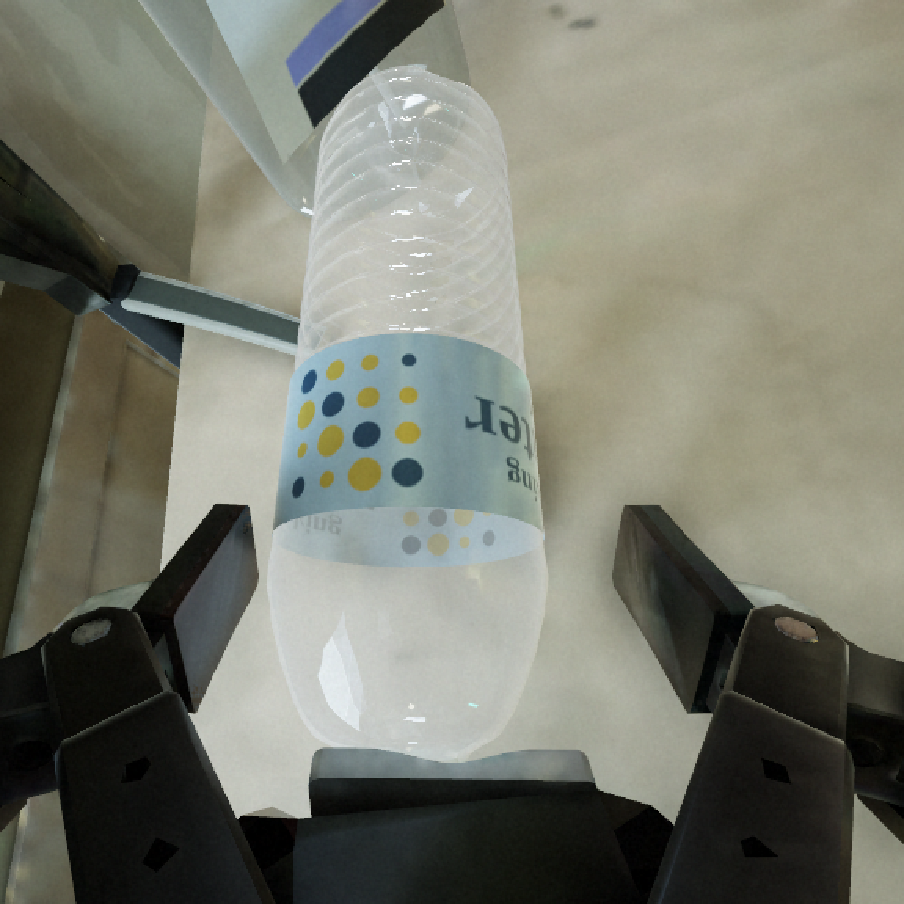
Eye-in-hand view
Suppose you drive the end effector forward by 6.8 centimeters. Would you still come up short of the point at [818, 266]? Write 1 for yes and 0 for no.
0
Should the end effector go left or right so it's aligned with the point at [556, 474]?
right
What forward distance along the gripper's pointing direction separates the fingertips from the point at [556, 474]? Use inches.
0.8 inches
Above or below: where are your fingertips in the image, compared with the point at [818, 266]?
below
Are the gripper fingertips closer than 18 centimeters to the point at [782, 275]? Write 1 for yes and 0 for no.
1
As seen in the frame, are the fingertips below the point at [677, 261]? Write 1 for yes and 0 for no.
1
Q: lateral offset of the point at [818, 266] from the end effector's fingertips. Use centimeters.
right: 10.8 centimeters
